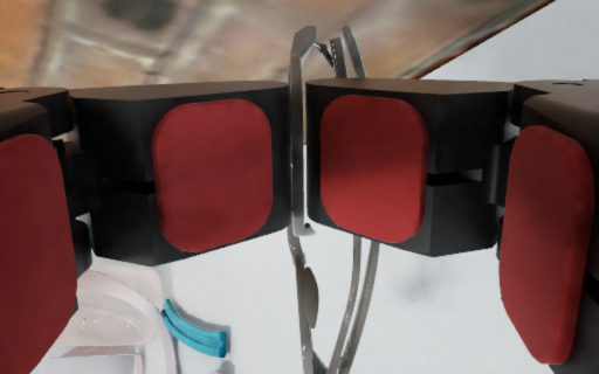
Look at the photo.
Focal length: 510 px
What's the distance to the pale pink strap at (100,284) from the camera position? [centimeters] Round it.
56 cm

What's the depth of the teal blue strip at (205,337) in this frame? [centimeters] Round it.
45 cm

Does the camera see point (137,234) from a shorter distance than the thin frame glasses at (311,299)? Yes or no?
Yes

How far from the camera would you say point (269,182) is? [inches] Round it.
5 in

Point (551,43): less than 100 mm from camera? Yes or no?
No

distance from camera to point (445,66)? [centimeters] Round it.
26 cm

